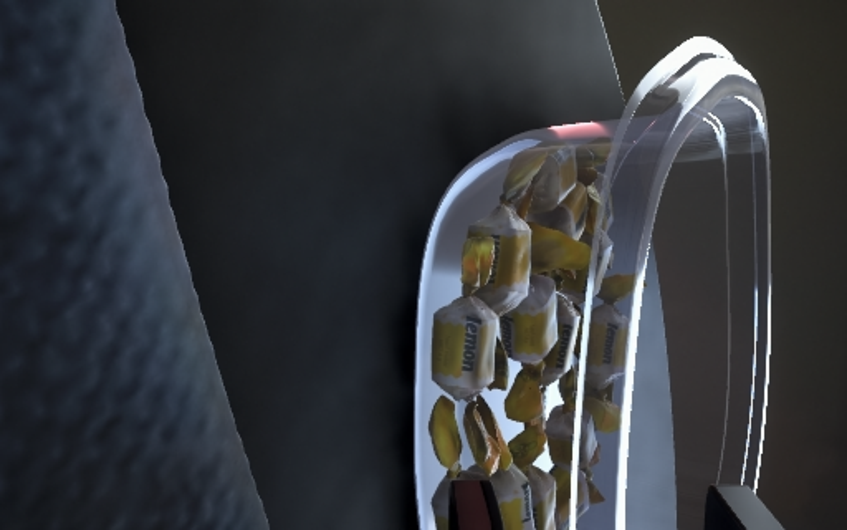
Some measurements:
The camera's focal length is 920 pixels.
The vertical component of point (287, 494)'s offset from the gripper axis, in the wrist image, is 0.4 cm up.
The vertical component of point (399, 178)'s offset from the gripper axis, in the wrist image, is 5.9 cm up.
The forward distance from the fingertips along the gripper's axis to point (287, 494) is 0.6 cm.
